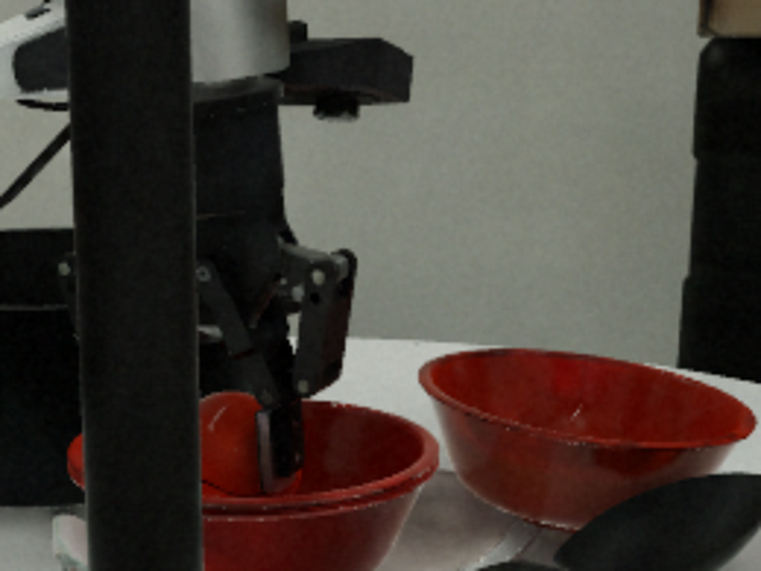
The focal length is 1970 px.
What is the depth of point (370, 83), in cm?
83.7
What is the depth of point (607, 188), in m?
2.050
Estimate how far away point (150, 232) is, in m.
0.438
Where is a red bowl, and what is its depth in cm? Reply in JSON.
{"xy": [595, 452], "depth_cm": 88.2}
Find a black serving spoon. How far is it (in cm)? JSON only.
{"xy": [657, 563], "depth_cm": 87.5}
